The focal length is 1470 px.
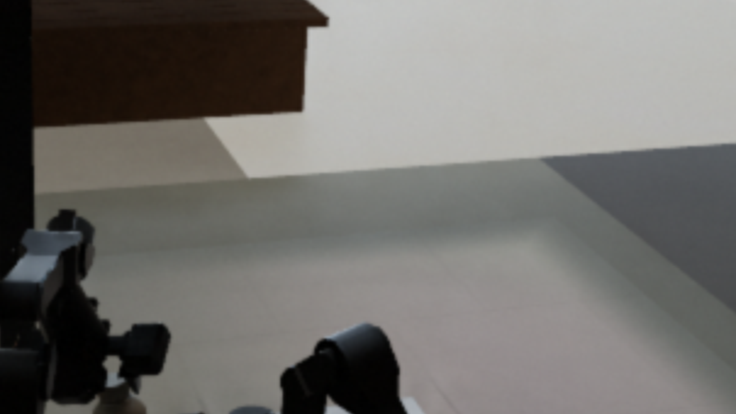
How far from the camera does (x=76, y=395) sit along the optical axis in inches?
64.34

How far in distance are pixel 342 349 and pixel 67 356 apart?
1.109 ft

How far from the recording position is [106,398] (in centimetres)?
175.6

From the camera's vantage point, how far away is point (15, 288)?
139.5 cm

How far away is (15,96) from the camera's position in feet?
6.142

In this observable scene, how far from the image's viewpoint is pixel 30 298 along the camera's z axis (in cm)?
139.2

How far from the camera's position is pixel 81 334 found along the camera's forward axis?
5.407 feet

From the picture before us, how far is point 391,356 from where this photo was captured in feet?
5.134

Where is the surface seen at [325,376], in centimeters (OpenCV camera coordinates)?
(-4.5, 17.6, 154.1)

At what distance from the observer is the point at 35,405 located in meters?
1.340

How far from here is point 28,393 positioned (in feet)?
4.386

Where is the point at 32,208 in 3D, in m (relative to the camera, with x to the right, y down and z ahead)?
(-0.445, 0.002, 1.940)

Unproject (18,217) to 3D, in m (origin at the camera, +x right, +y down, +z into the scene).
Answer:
(-0.464, 0.015, 1.938)
